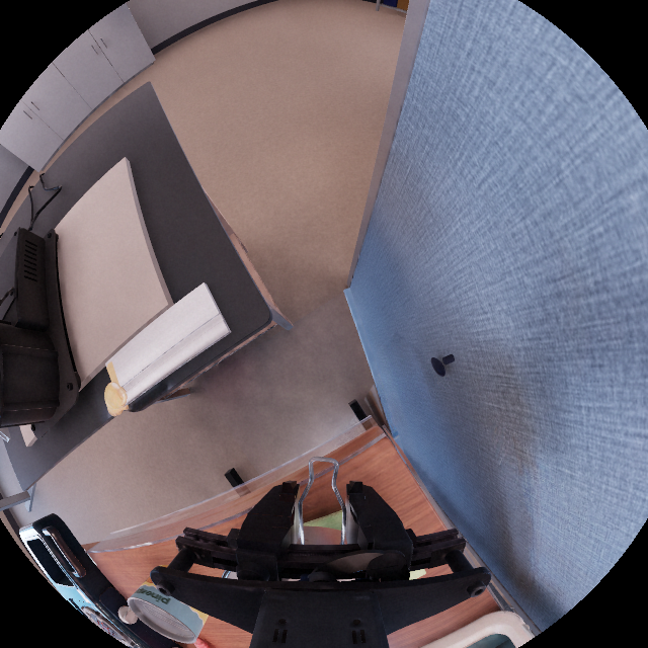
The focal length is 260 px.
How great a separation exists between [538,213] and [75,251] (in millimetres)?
383

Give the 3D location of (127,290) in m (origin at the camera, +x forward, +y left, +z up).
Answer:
(0.162, 0.154, 0.027)

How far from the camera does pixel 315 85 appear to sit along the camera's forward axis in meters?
1.062

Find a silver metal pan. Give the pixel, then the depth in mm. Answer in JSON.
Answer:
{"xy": [315, 536], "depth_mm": 102}

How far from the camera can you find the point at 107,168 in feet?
0.638

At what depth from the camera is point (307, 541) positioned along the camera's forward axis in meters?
0.096

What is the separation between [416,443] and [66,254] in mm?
761

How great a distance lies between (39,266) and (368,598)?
13.44 inches

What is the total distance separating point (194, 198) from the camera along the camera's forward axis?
182 mm

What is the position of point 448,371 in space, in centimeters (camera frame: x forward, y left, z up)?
(31.3, -16.4, -6.2)

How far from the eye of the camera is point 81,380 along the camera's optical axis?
0.504ft

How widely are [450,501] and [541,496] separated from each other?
0.347m

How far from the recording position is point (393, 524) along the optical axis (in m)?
0.066

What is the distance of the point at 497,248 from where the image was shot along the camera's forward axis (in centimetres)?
15.8

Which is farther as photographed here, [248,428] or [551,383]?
[248,428]

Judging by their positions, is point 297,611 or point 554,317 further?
point 554,317

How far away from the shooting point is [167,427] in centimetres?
84.2

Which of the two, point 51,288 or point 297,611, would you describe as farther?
point 51,288
